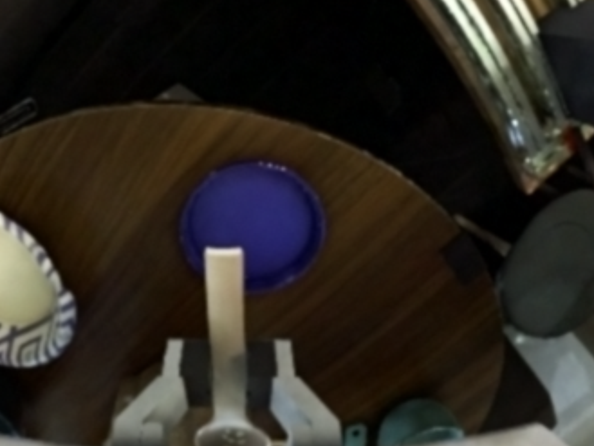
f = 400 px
### From the camera's point of view, is the chair at x=564, y=255 or the spoon at x=233, y=383 farther away?
The chair

### What depth does the camera see point x=185, y=269 at in metres?
0.283 metres

### From the chair at x=564, y=255, how far is point x=278, y=24 in metres?
1.203 metres

### Which sits closer to the camera, the purple lid at x=257, y=201 or point x=515, y=136, in this frame?
The purple lid at x=257, y=201

### Tell me the distance from the camera to point x=555, y=64. (Unit: metres)
0.452 metres

### What depth would a depth sensor at the camera report for point x=278, y=24 in metres?
1.174 metres

### How far off is point x=309, y=208 from whoever took this picture in metres?
0.274 metres

### Determine the distance from the purple lid at x=257, y=201 to the spoon at x=233, y=383. (Unit: metres)
0.151 metres

